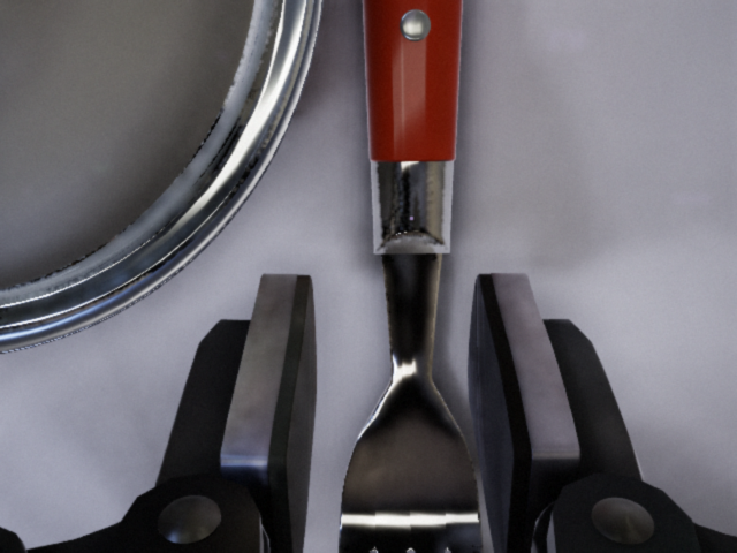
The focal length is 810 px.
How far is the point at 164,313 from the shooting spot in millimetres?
139

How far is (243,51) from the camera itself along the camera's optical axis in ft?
0.30

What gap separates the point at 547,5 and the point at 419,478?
3.24 inches

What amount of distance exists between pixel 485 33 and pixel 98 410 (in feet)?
0.30

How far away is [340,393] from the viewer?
5.56 inches

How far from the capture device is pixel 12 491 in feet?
0.47

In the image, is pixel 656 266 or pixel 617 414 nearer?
pixel 617 414

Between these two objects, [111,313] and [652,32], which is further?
[652,32]

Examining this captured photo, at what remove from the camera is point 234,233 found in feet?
0.45

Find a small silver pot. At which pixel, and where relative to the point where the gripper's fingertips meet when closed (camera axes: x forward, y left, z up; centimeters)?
(210, 234), offset (-1.6, 2.3, 1.2)

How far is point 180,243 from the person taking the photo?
0.323 feet

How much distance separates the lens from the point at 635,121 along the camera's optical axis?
13.3 cm

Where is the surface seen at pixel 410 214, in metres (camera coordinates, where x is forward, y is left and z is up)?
(0.124, -0.006, 0.009)

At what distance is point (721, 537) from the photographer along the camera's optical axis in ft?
0.24

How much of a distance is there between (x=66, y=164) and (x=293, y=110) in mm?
26

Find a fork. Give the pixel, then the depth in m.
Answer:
[410, 469], 0.140 m

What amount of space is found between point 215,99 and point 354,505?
0.08 m

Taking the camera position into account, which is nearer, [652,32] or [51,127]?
[51,127]

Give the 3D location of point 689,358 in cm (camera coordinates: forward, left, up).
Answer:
(14.0, -5.5, -1.4)
